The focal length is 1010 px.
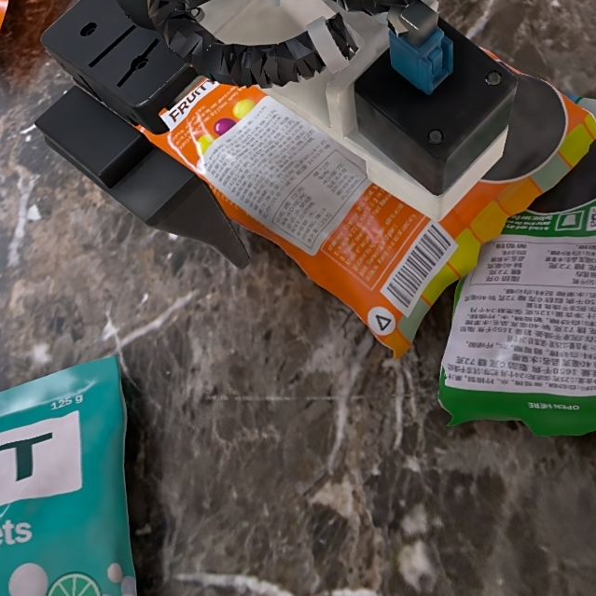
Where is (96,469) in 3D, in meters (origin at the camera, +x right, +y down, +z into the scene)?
(-0.068, 0.058, 0.349)

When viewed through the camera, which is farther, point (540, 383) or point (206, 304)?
point (206, 304)

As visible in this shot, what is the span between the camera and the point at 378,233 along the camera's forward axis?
1.181 ft

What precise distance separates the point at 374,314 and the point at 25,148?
172 millimetres

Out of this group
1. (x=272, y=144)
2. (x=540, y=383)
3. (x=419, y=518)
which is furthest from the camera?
(x=272, y=144)

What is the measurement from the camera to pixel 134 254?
16.07 inches

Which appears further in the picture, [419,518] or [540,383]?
[419,518]

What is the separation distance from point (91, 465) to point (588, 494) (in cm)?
17.4

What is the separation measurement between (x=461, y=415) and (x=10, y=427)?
0.521 ft

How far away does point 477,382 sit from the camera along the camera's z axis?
13.56 inches

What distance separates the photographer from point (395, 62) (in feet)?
0.783

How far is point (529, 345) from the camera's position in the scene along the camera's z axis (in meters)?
0.338

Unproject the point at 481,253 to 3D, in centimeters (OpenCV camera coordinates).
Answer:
(6.8, -1.7, 37.2)

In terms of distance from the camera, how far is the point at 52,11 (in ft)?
1.508

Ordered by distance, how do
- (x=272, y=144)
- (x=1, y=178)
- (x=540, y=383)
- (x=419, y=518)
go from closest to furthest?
(x=540, y=383), (x=419, y=518), (x=272, y=144), (x=1, y=178)

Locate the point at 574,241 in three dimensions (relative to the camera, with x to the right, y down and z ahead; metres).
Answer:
(0.099, -0.020, 0.355)

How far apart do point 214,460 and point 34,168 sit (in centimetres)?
14.8

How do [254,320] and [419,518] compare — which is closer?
[419,518]

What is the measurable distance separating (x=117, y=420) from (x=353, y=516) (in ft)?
0.294

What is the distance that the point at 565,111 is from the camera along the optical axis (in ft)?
1.253

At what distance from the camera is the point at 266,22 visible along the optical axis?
27.6cm

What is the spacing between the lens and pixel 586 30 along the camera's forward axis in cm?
43.9

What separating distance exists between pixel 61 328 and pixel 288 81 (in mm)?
203
